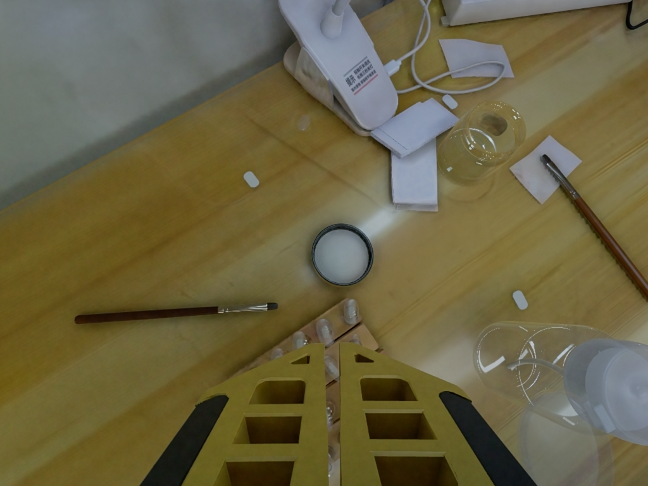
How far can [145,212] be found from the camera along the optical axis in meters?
0.274

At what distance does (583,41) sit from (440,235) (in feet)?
0.814

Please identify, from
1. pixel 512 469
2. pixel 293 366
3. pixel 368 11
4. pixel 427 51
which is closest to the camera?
pixel 512 469

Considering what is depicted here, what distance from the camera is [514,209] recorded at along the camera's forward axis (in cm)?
28.4

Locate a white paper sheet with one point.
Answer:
(466, 48)

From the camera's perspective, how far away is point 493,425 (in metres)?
0.249

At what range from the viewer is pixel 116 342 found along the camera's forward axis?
0.253 meters

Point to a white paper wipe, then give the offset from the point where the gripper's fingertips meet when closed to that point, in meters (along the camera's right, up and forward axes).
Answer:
(529, 167), offset (0.178, 0.099, 0.193)

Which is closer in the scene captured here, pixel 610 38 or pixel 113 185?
pixel 113 185

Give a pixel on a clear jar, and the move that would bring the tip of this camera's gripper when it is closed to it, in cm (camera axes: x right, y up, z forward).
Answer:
(485, 126), offset (13.3, 13.0, 18.0)

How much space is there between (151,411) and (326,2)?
1.090 feet

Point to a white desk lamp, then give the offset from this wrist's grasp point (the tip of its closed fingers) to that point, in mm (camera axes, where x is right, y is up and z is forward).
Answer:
[343,70], offset (13, 168, 163)

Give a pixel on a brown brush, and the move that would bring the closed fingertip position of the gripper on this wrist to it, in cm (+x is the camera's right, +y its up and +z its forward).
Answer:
(164,314), offset (-12.3, -2.2, 15.4)

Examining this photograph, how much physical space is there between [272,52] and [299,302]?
0.790 feet

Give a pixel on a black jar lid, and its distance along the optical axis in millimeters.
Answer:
[350, 257], 268 millimeters

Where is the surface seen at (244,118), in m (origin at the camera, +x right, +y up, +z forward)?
(-0.071, 0.111, 0.294)

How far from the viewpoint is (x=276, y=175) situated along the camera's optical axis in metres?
0.284

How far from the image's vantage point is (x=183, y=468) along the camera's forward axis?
4.8cm

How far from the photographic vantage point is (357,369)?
0.252 ft

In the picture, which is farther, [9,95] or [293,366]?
[9,95]

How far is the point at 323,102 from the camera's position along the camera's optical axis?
0.290 metres

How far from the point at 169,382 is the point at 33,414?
0.099m

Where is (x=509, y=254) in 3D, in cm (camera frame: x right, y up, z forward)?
(15.5, -1.0, 27.6)
